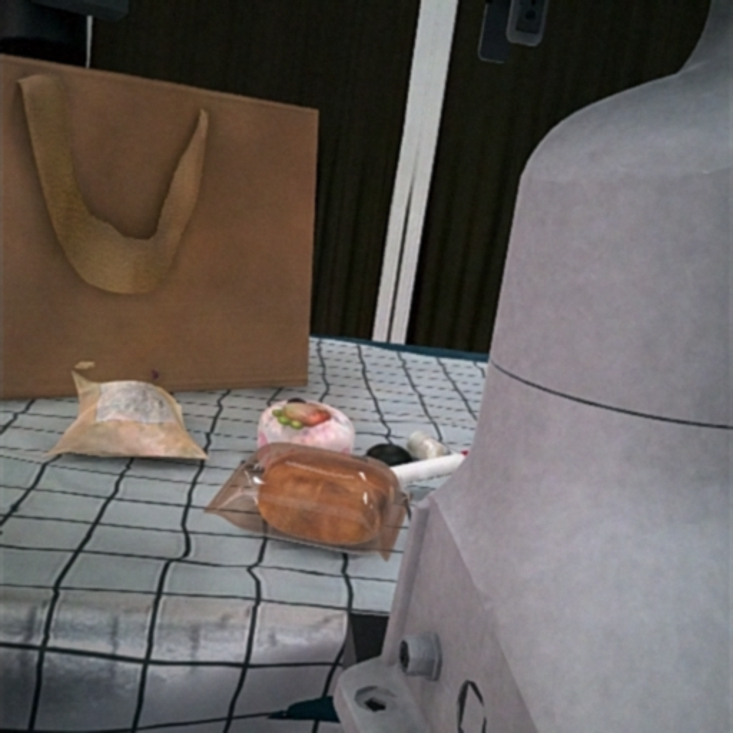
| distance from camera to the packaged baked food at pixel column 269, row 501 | 51.0 centimetres. |
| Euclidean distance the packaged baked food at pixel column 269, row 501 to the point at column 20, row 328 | 31.1 centimetres. |
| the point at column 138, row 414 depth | 62.3 centimetres. |
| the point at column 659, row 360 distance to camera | 27.5 centimetres. |
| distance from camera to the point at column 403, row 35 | 129.9 centimetres. |
